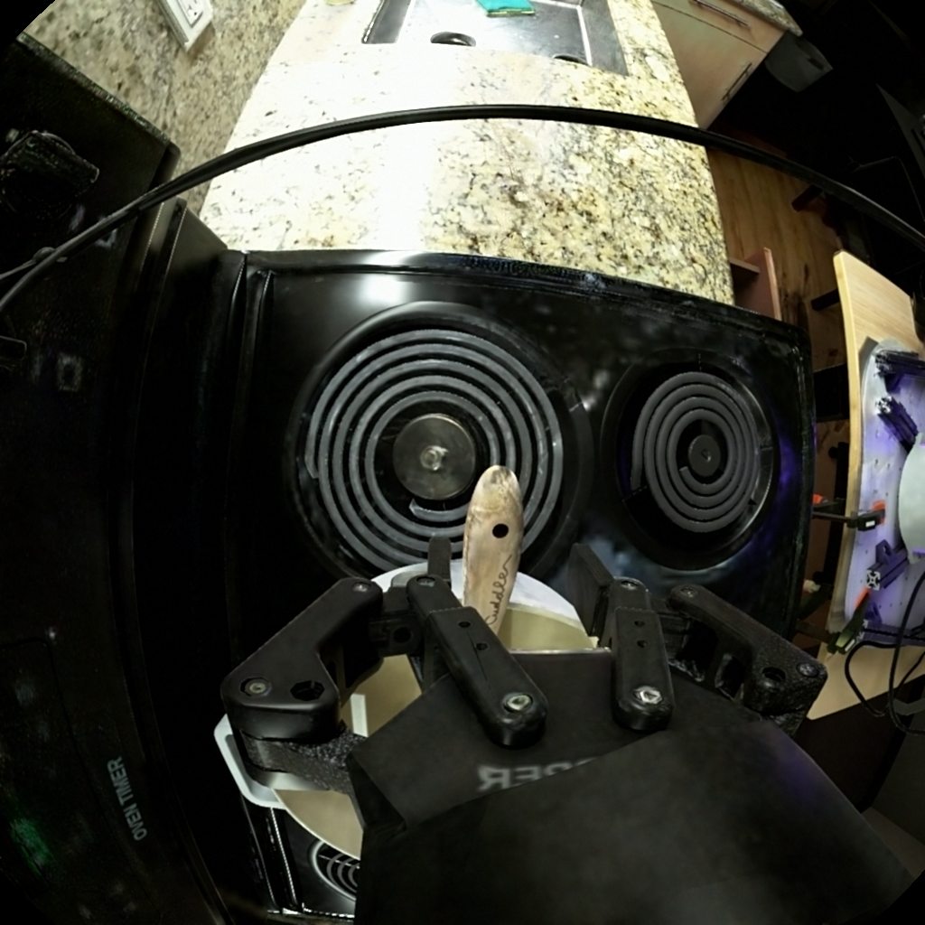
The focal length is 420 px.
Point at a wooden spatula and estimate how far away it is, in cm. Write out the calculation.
Position in the image: (492, 583)
Opposite edges: (463, 546), (521, 553)
Span in pixels = sqrt((521 - 463)^2 + (553 - 546)^2) = 58 px
Actual span ≈ 2.3 cm
Depth = focal length * actual span / span in pixels = 420 * 2.3 / 58 = 16.7 cm
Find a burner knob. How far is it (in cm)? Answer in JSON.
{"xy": [70, 188], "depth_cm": 9.4}
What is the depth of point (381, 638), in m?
0.111
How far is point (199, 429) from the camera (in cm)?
28.5
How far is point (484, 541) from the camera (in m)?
0.158
